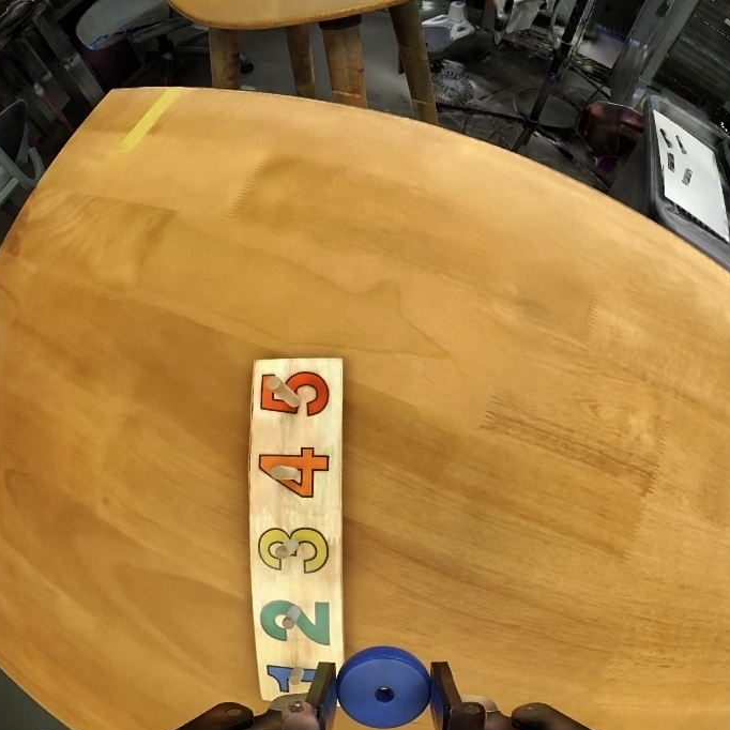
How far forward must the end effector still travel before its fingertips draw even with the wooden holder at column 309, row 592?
0.070 meters
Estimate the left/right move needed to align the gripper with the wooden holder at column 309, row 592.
left by 0.042 meters
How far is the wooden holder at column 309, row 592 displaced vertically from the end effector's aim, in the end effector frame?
up by 0.018 meters
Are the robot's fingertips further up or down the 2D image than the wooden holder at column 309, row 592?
down
